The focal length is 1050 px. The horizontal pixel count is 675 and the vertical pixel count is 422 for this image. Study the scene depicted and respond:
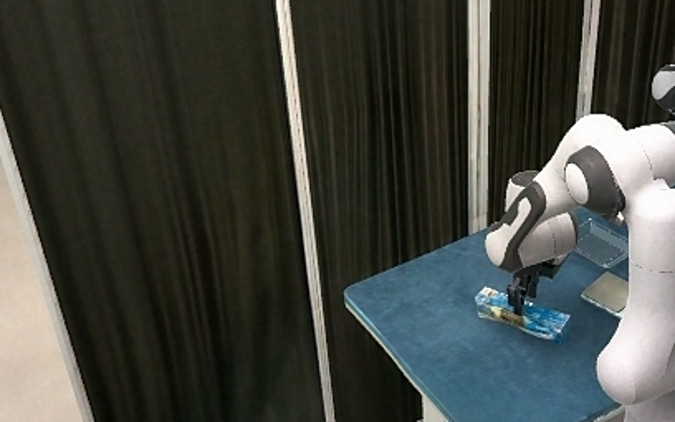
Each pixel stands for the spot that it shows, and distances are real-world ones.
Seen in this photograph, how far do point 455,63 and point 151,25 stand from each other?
76.5 cm

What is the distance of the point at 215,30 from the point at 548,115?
1109mm

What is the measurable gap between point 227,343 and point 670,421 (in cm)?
106.8

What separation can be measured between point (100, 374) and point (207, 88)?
28.77 inches

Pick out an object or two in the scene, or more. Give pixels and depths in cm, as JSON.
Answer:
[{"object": "blue long package", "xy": [538, 326], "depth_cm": 226.3}]

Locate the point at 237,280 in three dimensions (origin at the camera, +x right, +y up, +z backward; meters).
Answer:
(-0.226, -0.157, -2.382)

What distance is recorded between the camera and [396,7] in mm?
2231

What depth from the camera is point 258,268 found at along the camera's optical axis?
7.836 feet

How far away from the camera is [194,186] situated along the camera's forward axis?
2.196 m

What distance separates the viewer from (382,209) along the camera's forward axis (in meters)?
2.512

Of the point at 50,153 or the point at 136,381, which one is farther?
the point at 136,381

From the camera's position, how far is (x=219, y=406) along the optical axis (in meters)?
2.578

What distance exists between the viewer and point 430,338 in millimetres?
2304

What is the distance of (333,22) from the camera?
215.9 cm

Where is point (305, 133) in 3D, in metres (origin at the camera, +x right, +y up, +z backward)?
(-0.070, 0.168, -2.264)

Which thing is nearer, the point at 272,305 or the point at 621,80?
the point at 272,305

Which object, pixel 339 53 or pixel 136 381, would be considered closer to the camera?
pixel 339 53

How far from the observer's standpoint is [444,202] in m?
2.621
